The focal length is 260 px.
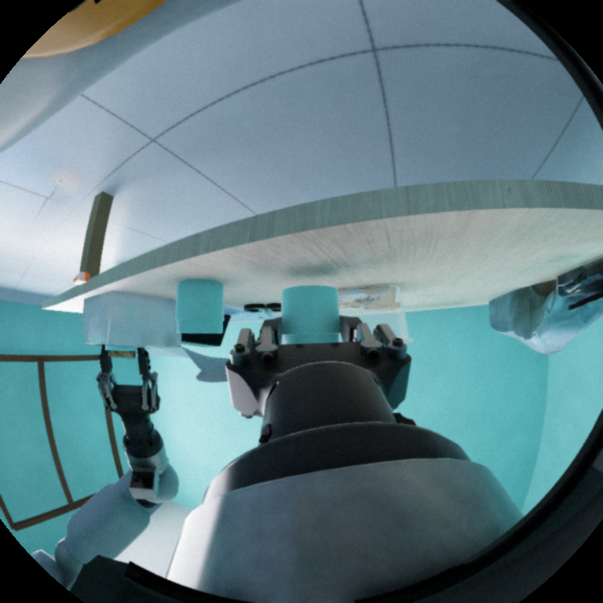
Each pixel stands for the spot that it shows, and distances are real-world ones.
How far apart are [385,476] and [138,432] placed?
0.41 m

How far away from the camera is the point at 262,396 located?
10.2 centimetres

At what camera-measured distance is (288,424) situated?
0.205 feet

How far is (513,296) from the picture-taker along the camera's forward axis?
37.4cm

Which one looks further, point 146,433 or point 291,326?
point 146,433

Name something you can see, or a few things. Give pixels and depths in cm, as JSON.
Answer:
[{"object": "blue holder", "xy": [199, 303], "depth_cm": 23.0}, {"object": "open cardboard box", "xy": [149, 329], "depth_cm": 30.2}]

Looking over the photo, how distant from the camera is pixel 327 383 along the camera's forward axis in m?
0.08

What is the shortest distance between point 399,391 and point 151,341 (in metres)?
0.31

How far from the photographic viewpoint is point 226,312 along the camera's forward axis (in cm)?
52.4

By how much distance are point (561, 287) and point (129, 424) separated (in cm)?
66.5

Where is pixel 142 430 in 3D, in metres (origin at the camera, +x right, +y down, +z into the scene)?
(-0.243, 0.198, 0.304)

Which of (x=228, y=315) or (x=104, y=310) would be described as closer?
(x=104, y=310)

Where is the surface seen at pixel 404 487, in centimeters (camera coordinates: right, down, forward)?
(1.3, 2.4, 2.4)

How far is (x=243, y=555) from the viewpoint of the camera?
1.8cm

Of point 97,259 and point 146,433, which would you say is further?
point 97,259

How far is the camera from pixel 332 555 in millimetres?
17

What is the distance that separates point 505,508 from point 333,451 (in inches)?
1.16

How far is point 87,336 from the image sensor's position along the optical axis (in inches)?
10.31
